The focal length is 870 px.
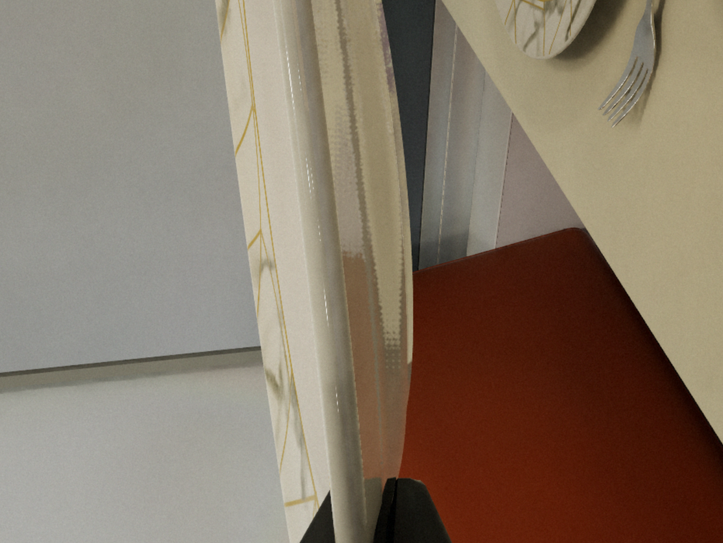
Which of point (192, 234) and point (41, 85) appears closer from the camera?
point (41, 85)

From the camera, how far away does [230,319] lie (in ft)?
3.89

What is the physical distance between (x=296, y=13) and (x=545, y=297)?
3.372 ft

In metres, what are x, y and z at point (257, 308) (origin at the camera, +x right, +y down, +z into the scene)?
(-0.036, 0.013, 0.303)

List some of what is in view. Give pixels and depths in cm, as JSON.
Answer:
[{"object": "silver fork", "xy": [647, 43], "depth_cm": 46.8}, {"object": "white marbled plate", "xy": [301, 140], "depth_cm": 6.4}]

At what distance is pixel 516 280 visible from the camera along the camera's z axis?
1.10 m

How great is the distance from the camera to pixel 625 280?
52.6 centimetres

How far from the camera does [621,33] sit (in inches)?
19.82

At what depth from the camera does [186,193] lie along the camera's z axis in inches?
41.79

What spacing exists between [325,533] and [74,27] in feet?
3.07

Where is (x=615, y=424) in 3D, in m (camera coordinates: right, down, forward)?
(0.266, 0.160, 0.902)

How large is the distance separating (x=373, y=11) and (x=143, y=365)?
44.79 inches

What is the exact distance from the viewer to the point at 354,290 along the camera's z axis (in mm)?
76

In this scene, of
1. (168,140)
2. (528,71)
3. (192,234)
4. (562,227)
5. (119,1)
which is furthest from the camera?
(562,227)

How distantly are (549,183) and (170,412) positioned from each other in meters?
0.60

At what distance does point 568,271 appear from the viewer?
1091 millimetres

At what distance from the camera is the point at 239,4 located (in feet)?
0.86
